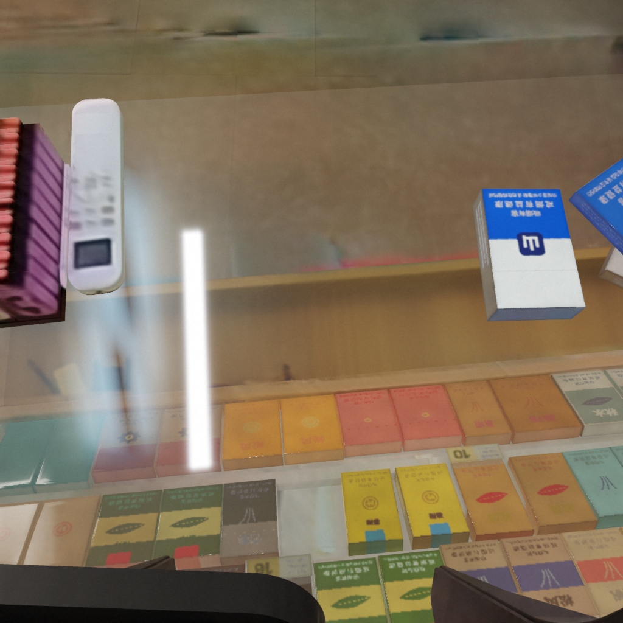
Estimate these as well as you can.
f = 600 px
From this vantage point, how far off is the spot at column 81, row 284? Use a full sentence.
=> In this image, the depth of the spot at column 81, row 284 is roughly 373 mm.
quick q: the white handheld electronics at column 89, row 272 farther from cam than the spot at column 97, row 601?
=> yes
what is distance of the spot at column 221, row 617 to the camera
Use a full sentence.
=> The photo places the spot at column 221, row 617 at a depth of 37 mm.
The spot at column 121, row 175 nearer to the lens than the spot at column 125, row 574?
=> no
